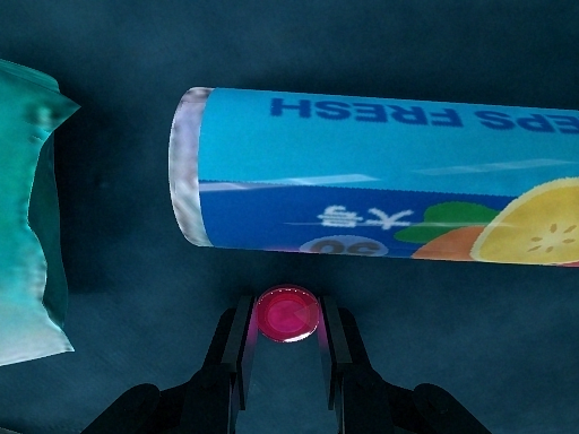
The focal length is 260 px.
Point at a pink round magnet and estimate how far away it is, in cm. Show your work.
Location: (277, 321)
Edge pixels: (255, 313), (318, 313)
Apparent size = 318 − 255 = 63 px
Actual size ≈ 2.8 cm
Distance = focal length × actual size / apparent size = 260 × 2.8 / 63 = 11.6 cm
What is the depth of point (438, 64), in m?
0.089
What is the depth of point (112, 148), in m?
0.098
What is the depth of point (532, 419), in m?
0.149
